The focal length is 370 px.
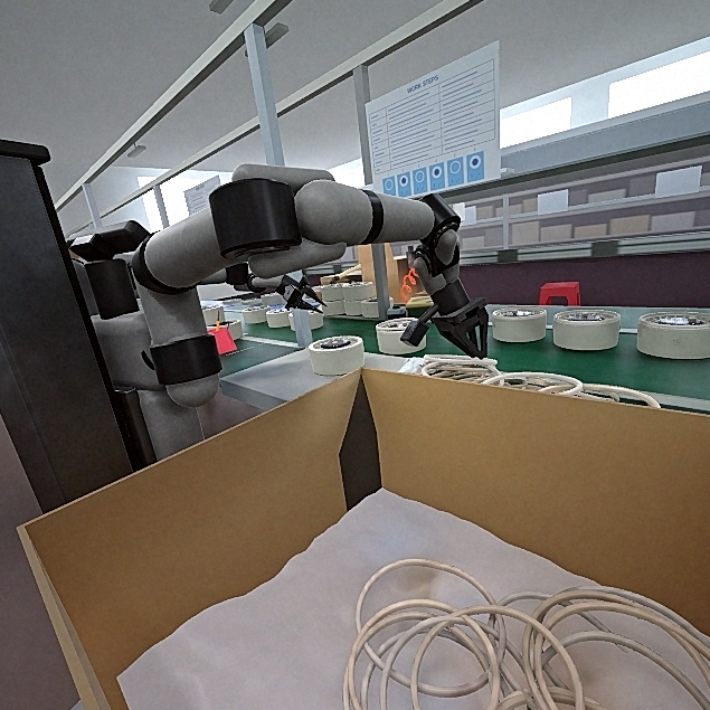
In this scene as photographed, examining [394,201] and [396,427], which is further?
[396,427]

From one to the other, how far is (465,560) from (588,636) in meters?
0.158

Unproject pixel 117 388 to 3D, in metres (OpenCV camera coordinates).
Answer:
(-0.393, 0.055, 0.616)

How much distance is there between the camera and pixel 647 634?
37.7cm

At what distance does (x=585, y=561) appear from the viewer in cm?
44.1

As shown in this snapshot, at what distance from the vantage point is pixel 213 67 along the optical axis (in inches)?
46.57

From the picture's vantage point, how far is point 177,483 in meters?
0.401

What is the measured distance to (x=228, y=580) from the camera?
525 mm

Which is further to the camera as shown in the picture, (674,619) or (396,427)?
(396,427)

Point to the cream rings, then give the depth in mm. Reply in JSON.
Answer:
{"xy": [546, 694], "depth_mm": 301}

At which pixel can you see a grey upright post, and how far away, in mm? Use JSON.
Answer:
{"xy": [266, 90], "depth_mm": 1034}

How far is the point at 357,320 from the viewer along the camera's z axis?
5.323ft

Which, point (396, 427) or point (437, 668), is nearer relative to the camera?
point (437, 668)

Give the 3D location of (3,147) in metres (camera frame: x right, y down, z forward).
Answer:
(-0.434, -0.257, 0.459)

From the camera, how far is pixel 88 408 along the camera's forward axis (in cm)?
55.4

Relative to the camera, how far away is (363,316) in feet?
5.381

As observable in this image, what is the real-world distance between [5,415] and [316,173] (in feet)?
1.821

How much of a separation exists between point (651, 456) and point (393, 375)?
0.301m

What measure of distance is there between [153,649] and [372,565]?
257mm
